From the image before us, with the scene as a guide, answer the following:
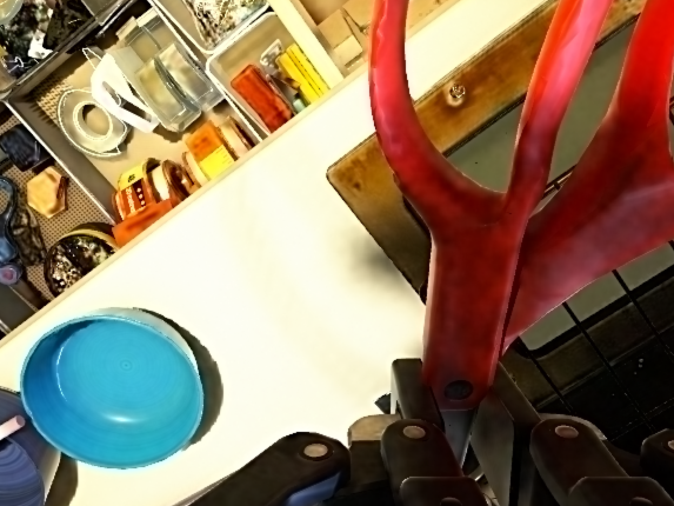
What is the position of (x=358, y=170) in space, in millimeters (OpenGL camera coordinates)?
(11, 44, -364)

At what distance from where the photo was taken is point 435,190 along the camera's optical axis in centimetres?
12.3

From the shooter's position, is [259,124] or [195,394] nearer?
[195,394]

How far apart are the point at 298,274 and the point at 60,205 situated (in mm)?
296

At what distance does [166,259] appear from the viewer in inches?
17.64

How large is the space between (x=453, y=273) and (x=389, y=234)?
245 mm

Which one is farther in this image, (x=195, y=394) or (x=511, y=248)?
(x=195, y=394)

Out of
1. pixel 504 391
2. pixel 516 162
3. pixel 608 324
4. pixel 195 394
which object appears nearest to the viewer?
pixel 516 162

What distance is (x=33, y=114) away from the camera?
0.587 meters

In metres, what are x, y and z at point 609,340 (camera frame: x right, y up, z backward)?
(0.160, -0.051, -0.397)

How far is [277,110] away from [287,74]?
0.029 m

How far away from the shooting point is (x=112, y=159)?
2.050 feet

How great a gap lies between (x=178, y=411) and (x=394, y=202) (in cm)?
22.8

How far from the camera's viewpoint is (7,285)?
0.667m

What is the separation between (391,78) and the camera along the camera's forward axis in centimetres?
11.2

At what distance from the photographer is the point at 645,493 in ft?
0.316

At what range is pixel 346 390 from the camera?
1.606 feet
